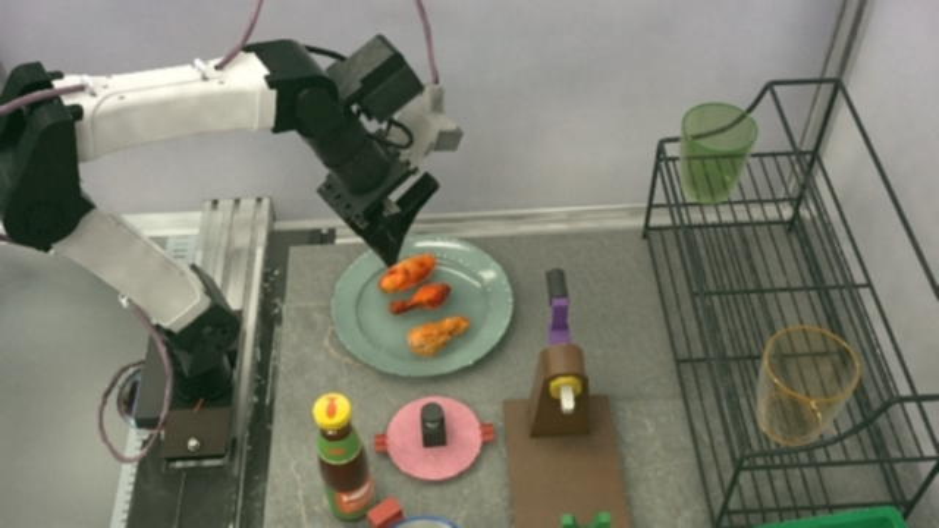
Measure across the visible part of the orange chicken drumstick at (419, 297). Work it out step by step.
Real span ≈ 7.6 cm
Edge pixels: (388, 303), (450, 293)
Apparent span = √((450 − 388)² + (303 − 293)²) = 63 px
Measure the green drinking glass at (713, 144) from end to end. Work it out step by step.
Real span ≈ 11.4 cm
Edge pixels: (695, 200), (727, 104)
Apparent span = √((727 − 695)² + (200 − 104)²) = 101 px
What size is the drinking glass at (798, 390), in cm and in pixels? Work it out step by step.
Real span ≈ 11.4 cm
Edge pixels: (774, 439), (828, 331)
Apparent span = √((828 − 774)² + (439 − 331)²) = 121 px
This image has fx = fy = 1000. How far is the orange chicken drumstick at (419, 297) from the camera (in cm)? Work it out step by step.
Distance from the camera = focal length × real span / apparent span = 1000 × 7.6 / 63 = 120.6 cm
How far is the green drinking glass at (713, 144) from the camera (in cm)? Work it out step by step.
Distance from the camera = focal length × real span / apparent span = 1000 × 11.4 / 101 = 112.9 cm
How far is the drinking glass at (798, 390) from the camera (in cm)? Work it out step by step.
Distance from the camera = focal length × real span / apparent span = 1000 × 11.4 / 121 = 94.2 cm
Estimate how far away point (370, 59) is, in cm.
97.0
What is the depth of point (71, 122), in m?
0.791
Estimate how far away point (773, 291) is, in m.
1.067
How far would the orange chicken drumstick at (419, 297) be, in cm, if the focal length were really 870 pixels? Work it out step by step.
Distance from the camera = focal length × real span / apparent span = 870 × 7.6 / 63 = 105.0 cm
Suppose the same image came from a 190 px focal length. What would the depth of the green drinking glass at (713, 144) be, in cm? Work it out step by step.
Distance from the camera = focal length × real span / apparent span = 190 × 11.4 / 101 = 21.4 cm
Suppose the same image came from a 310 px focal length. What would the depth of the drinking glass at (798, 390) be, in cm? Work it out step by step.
Distance from the camera = focal length × real span / apparent span = 310 × 11.4 / 121 = 29.2 cm
